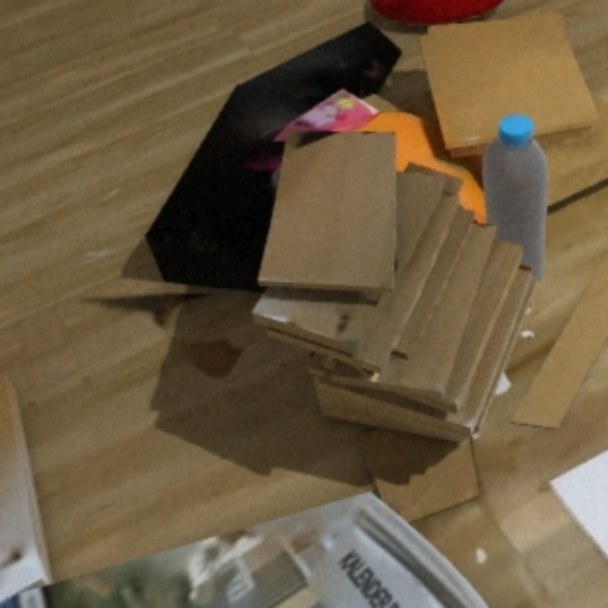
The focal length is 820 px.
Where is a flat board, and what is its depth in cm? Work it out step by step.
Pixel: (430, 471)
Endpoints: (374, 484), (474, 448)
Size in pixels = √((474 - 374)² + (484 - 448)²) = 106 px
Physical size ≈ 10.1 cm
Distance = focal length × physical size / size in pixels = 820 × 10.1 / 106 = 78.1 cm
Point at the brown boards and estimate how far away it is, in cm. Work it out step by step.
Pixel: (475, 87)
Endpoints: (431, 93), (578, 68)
Size in pixels = √((578 - 431)² + (93 - 68)²) = 149 px
Physical size ≈ 18.1 cm
Distance = focal length × physical size / size in pixels = 820 × 18.1 / 149 = 99.6 cm
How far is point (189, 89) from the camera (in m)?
1.31
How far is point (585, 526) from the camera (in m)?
0.72
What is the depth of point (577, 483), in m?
0.75
